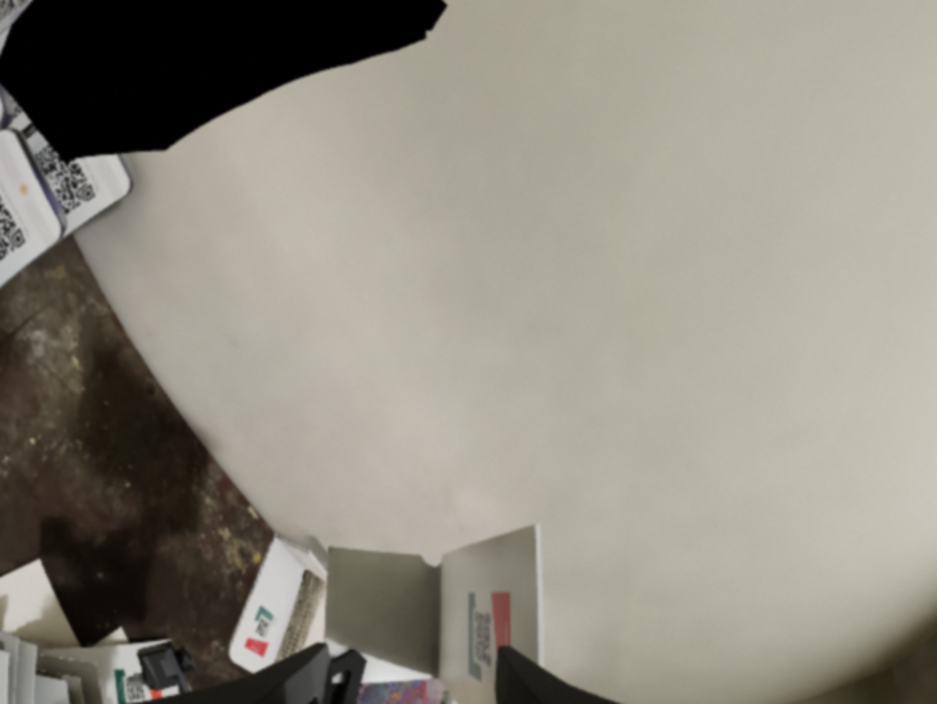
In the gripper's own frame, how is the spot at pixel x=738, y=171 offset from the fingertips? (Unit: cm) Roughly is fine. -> 22 cm to the right, 20 cm up, 17 cm forward
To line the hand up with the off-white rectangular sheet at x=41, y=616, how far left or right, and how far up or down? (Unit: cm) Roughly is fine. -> 35 cm to the left, 17 cm down
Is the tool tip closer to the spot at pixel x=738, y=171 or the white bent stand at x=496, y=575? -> the white bent stand at x=496, y=575
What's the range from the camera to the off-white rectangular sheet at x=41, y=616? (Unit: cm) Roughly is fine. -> ~27 cm
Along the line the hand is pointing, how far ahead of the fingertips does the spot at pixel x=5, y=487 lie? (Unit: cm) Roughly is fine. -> ~19 cm
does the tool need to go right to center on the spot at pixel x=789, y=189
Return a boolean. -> true
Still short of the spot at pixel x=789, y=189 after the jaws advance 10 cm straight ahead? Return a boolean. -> true
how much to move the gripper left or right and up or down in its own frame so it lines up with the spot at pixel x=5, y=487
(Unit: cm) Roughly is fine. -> 38 cm to the left, 5 cm down
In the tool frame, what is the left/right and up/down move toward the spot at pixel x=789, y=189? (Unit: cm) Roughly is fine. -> 27 cm to the right, 20 cm up
